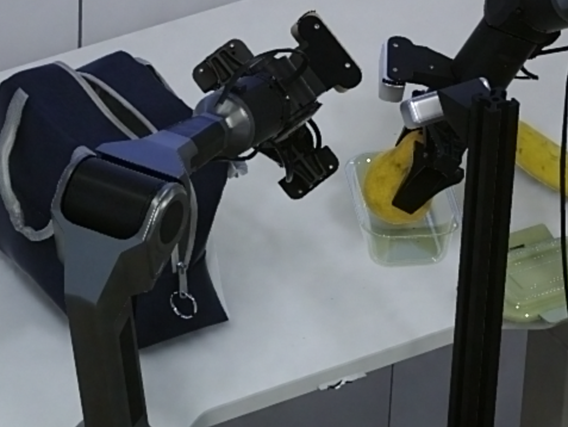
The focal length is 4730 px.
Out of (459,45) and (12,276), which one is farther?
(459,45)

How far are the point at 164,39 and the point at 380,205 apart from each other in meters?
0.421

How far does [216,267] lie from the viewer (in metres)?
4.418

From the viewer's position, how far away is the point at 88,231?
3.830m

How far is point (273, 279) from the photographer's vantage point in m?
4.488

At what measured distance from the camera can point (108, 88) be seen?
437.4 centimetres

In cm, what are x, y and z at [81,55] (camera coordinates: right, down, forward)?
(-20.5, -16.0, 479.5)

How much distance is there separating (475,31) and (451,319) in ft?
0.890

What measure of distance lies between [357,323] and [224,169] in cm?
21.7

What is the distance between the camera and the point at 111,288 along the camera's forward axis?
383.4 centimetres

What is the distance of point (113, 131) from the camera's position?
433.3 centimetres

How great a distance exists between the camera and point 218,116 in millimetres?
3959

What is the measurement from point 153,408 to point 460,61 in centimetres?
44.4

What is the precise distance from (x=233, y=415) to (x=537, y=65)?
2.135 ft

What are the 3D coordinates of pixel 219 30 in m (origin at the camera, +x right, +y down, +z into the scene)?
(-0.066, -0.187, 4.844)

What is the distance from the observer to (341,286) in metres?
4.483

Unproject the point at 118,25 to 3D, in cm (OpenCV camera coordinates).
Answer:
(-16.9, -19.1, 483.3)

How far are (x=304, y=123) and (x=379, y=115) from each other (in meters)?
0.581

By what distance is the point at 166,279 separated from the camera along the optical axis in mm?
4332
